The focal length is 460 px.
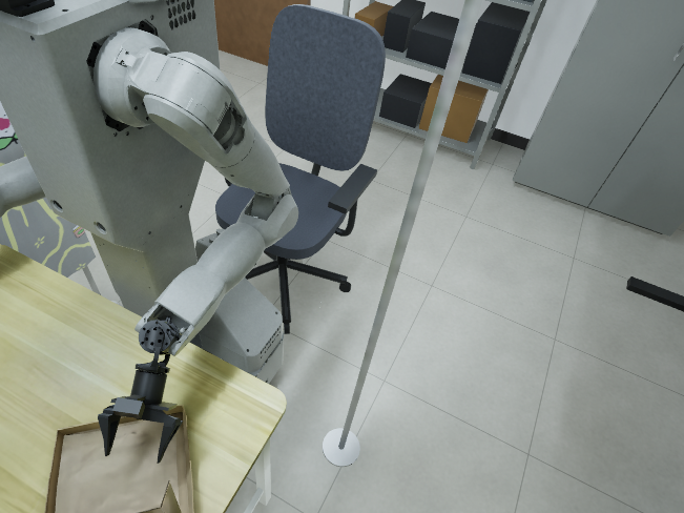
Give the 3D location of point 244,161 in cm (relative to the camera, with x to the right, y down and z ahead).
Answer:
(-18.7, -18.1, 87.9)

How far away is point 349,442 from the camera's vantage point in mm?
1709

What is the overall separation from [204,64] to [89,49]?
17.4cm

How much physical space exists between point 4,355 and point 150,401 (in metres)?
0.48

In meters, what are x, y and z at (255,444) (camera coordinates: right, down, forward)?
(-0.182, 0.396, 0.953)

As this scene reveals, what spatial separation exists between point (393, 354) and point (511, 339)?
564 millimetres

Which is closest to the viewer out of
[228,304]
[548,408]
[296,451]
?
[228,304]

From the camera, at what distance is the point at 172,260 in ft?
3.67

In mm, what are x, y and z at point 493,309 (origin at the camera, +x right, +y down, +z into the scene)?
(721, 256, 2242)

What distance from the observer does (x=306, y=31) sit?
5.475 ft

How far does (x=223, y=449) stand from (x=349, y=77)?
4.320 feet

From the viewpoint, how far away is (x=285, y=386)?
1843 millimetres

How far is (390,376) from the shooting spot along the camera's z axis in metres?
1.93

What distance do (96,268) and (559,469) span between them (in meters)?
2.15

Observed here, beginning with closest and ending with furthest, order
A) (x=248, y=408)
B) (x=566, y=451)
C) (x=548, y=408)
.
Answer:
(x=248, y=408)
(x=566, y=451)
(x=548, y=408)

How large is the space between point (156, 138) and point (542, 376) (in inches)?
71.73

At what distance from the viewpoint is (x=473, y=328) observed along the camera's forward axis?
7.059ft

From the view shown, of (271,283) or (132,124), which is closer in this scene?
(132,124)

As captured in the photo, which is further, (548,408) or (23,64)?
(548,408)

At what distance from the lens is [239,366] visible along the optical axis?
1.59m

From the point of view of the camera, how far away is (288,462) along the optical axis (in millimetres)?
1643

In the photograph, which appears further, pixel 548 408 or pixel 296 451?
pixel 548 408

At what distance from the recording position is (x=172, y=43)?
0.85m
